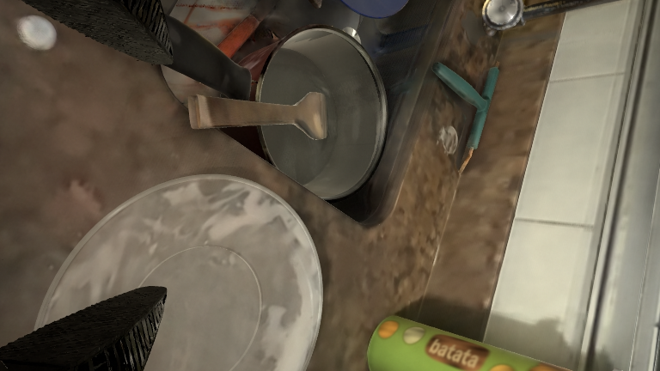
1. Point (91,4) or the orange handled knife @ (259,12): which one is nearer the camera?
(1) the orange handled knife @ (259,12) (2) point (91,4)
2
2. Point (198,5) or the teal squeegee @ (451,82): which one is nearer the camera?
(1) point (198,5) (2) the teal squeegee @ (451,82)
1
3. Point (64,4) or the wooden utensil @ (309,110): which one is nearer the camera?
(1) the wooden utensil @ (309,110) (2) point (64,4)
2
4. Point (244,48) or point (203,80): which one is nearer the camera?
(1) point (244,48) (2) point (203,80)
2
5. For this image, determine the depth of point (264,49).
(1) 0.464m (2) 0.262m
1
